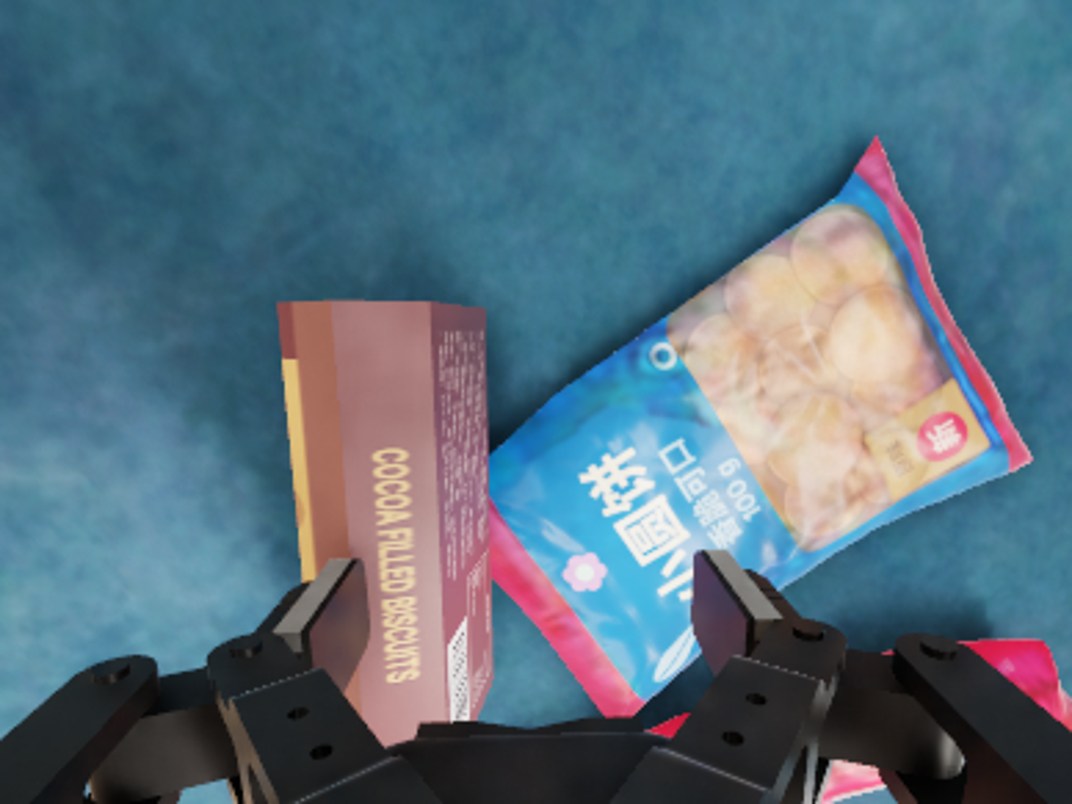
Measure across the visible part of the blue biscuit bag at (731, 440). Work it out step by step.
Physical span ~ 17.4 cm
Opposite edges: (500, 587), (944, 305)
Apparent span = sqrt((944 - 500)**2 + (587 - 305)**2) = 526 px
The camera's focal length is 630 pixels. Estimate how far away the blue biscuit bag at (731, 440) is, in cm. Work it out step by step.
Distance from the camera = focal length * physical span / apparent span = 630 * 17.4 / 526 = 20.8 cm
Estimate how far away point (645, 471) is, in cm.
20.9
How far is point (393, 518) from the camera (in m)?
0.154
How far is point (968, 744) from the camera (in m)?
0.083
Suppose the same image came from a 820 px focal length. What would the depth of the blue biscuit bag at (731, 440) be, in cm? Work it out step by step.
Distance from the camera = focal length * physical span / apparent span = 820 * 17.4 / 526 = 27.1 cm
